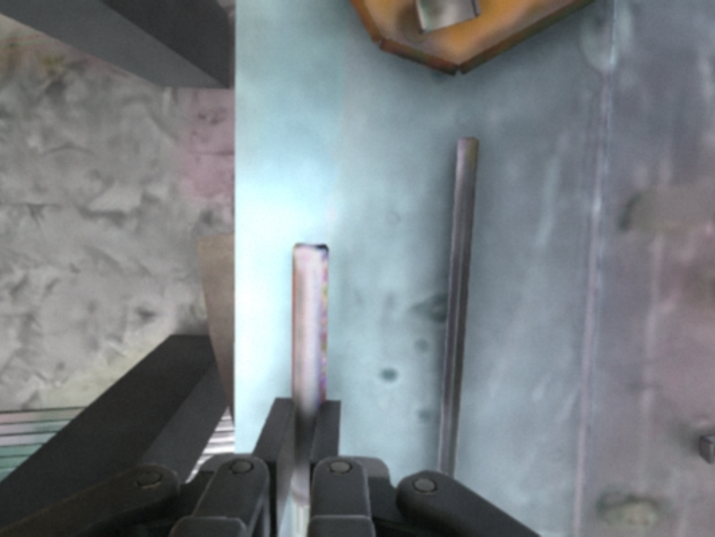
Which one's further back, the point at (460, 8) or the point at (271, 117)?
the point at (271, 117)
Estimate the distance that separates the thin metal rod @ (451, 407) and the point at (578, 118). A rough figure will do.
about 10 cm
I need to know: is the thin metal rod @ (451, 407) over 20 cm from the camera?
no
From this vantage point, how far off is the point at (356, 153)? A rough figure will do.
about 16 cm
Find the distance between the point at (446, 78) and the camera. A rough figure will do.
about 15 cm
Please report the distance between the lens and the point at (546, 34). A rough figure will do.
about 15 cm
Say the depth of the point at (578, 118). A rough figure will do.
about 15 cm
